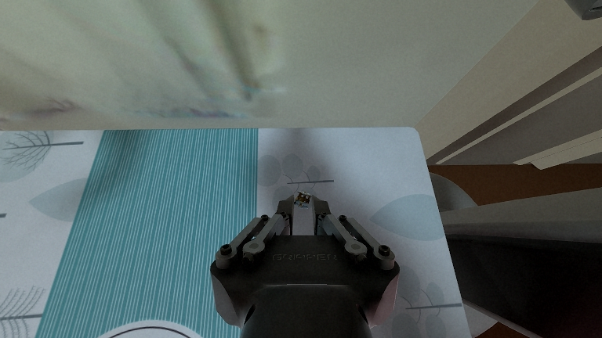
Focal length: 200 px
Does the gap between the lens and the spot at (224, 300) exceed 130 millimeters?
A. Yes
B. No
B. No
Am I right that the spot at (481, 207) is closer to the camera than the spot at (574, 280), or not?
A. No
B. Yes
A. No
I'd like the distance from the camera to the spot at (311, 244).
A. 112 millimeters
B. 235 millimeters
A. 112 millimeters
Give me the range from the camera to the spot at (458, 213).
A. 470 millimeters
B. 167 millimeters
C. 280 millimeters
A. 470 millimeters
which of the spot at (222, 257) and the spot at (257, 224) does the camera see from farther away
A. the spot at (222, 257)
B. the spot at (257, 224)
B. the spot at (257, 224)
